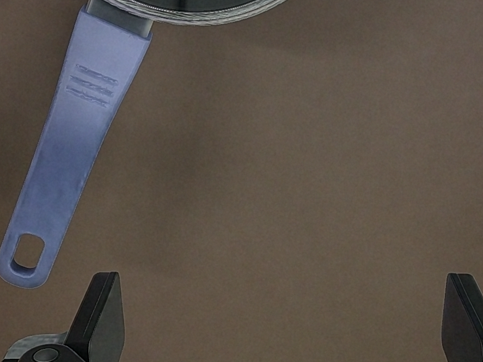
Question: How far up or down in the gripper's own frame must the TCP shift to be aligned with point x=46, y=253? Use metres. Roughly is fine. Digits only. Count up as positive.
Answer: -0.09

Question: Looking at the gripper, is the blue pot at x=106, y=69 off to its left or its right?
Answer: left

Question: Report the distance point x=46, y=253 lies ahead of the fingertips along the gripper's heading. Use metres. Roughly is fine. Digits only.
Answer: 0.20

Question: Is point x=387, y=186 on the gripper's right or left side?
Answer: right

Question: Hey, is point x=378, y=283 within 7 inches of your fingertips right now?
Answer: nope

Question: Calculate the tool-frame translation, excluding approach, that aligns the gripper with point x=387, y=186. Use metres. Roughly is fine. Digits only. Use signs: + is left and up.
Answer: (-0.08, -0.09)

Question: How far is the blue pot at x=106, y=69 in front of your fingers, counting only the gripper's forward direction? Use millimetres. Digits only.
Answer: 211

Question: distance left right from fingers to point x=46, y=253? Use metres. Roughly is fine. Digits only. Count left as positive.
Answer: +0.13

